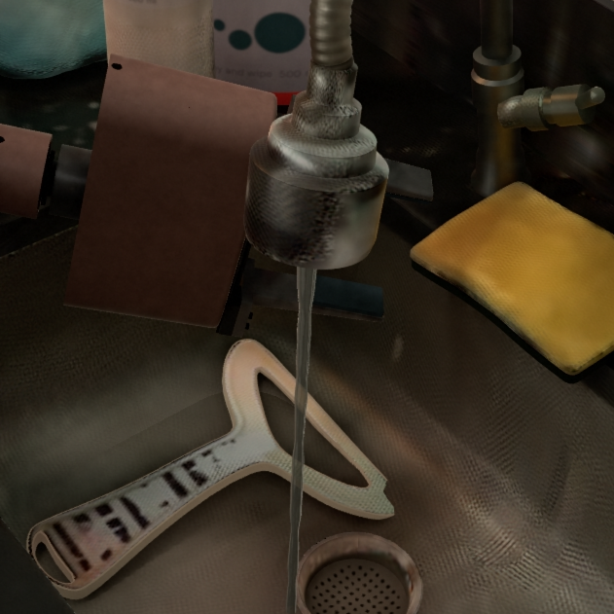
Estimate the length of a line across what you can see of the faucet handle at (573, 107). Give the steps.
Real size ≈ 2.1 cm
Edges: (571, 85), (576, 124)
Apparent size = sqrt((576 - 571)^2 + (124 - 85)^2) = 39 px
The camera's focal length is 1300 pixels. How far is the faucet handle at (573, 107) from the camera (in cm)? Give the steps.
Depth = focal length * real size / apparent size = 1300 * 2.1 / 39 = 70.0 cm
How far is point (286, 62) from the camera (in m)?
0.807
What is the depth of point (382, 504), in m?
0.790
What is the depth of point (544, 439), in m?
0.738
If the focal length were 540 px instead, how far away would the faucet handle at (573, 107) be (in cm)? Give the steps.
Depth = focal length * real size / apparent size = 540 * 2.1 / 39 = 29.1 cm
